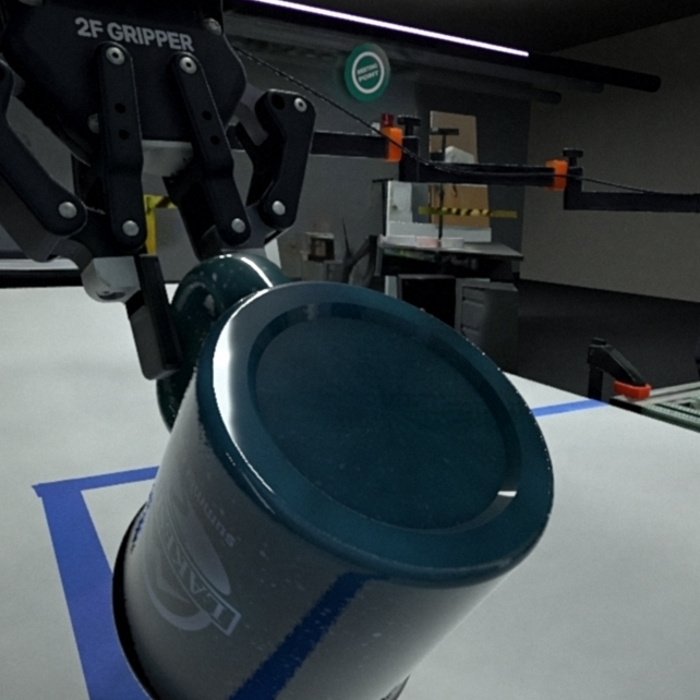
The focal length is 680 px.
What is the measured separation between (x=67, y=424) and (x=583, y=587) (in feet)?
1.453

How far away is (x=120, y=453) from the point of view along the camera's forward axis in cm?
52.6

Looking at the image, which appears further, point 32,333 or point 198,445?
point 32,333

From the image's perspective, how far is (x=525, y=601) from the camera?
329mm

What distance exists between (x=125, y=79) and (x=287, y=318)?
105mm

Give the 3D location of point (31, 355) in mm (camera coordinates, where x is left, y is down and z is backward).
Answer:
(397, 8, -864)

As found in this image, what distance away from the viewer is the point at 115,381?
0.746 m

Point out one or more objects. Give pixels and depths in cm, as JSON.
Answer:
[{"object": "dark mug", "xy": [297, 542], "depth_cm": 13.4}]

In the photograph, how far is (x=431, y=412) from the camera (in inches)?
7.01

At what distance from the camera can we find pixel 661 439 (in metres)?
0.576

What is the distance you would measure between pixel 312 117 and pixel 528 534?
7.27 inches

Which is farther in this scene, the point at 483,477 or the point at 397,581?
the point at 483,477

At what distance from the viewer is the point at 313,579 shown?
0.138 metres

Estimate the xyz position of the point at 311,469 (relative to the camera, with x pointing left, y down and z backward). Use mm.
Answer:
(8, 26, -148)

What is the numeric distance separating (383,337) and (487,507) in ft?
0.188

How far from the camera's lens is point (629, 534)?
1.313 ft

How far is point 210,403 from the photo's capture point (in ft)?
0.483

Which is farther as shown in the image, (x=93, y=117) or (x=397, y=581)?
(x=93, y=117)
